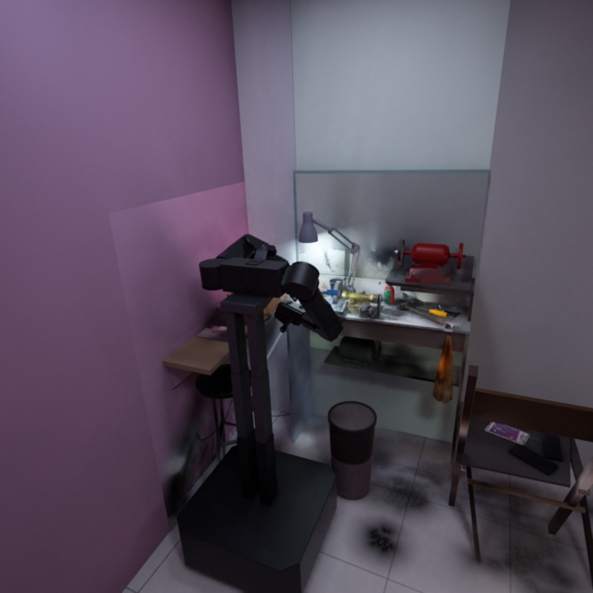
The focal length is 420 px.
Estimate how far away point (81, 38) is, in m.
1.36
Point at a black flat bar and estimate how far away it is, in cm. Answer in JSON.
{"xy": [546, 469], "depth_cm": 170.4}
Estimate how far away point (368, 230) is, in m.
2.35
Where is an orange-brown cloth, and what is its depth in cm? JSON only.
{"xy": [441, 394], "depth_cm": 218.4}
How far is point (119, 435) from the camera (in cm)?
171.5
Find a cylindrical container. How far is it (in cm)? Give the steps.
Pixel: (345, 433)
Edges: (344, 498), (353, 401)
Size in pixels = sqrt((353 - 344)^2 + (498 - 401)^2) = 97 px
Actual size ≈ 51.9 cm
Distance = focal length * actual size / size in pixels = 420 * 51.9 / 97 = 224.7 cm
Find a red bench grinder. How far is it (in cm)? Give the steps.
Pixel: (427, 269)
Edges: (428, 283), (430, 243)
Size in pixels = sqrt((430 - 428)^2 + (283 - 243)^2) = 40 px
Actual size ≈ 20.4 cm
Distance = focal length * actual size / size in pixels = 420 * 20.4 / 40 = 214.2 cm
